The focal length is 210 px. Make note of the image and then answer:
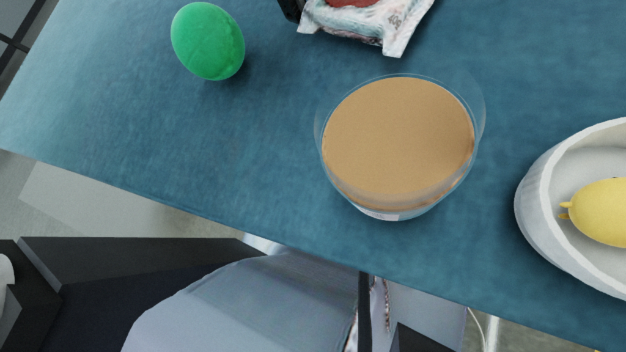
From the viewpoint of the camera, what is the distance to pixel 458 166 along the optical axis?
0.082 metres

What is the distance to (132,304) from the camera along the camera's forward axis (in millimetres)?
305

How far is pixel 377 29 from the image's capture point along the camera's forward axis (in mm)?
150

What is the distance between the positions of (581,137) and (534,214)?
3.7 centimetres

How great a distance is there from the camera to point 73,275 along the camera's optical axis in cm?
25.1

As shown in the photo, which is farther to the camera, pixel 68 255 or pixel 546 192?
pixel 68 255

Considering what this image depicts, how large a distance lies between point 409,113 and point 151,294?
1.398 ft

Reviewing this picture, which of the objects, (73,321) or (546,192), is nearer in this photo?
(546,192)

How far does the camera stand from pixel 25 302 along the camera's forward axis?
20.6cm

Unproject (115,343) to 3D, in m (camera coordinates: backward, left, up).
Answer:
(-0.299, 0.276, -0.235)

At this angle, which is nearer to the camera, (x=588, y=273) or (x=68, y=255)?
(x=588, y=273)

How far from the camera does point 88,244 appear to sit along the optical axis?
0.330 meters

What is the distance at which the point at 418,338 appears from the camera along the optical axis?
429mm

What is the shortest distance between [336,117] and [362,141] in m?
0.019

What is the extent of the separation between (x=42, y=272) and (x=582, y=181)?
1.584ft

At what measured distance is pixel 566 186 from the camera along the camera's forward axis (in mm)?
105

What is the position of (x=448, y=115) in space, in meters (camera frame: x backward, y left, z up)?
(-0.089, -0.056, 0.025)

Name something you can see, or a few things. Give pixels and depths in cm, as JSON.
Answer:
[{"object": "clear jar", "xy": [377, 157], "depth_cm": 9.4}, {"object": "green ball", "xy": [202, 24], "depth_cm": 17.2}]
